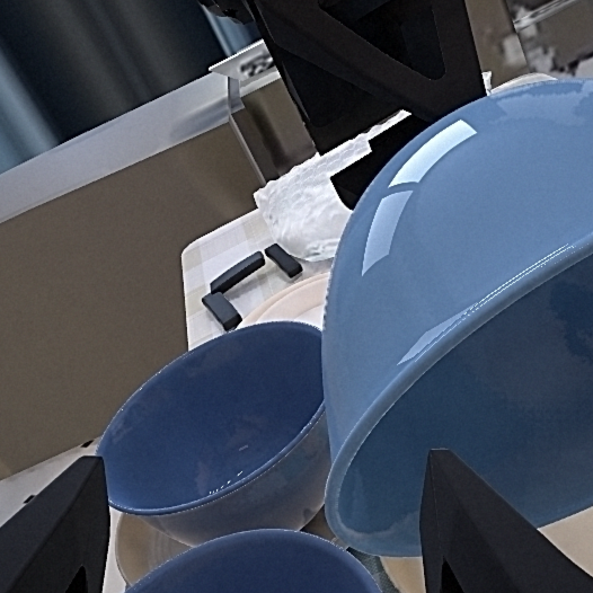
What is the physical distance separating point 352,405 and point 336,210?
80.7 centimetres

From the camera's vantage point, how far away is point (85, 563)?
0.337 ft

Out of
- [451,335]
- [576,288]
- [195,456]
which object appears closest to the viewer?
[451,335]

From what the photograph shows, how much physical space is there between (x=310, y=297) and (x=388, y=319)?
0.723 m

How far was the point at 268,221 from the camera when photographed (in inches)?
43.87

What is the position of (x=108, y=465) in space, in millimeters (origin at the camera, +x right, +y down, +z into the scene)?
(-119, 107, 521)

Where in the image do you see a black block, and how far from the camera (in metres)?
(212,299), 1.042 metres

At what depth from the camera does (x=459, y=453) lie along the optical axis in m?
0.292

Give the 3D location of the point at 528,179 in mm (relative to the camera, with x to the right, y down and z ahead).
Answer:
(50, -25, 182)

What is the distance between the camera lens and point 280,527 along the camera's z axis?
476mm

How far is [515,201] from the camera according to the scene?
179 mm

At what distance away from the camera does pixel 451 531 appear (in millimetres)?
97

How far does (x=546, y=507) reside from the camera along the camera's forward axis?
0.292m

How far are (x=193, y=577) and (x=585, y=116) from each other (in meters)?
0.303

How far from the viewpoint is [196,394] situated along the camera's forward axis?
58.4cm

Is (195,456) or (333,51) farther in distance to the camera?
(195,456)

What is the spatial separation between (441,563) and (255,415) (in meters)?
0.490

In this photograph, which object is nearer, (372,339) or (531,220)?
(531,220)
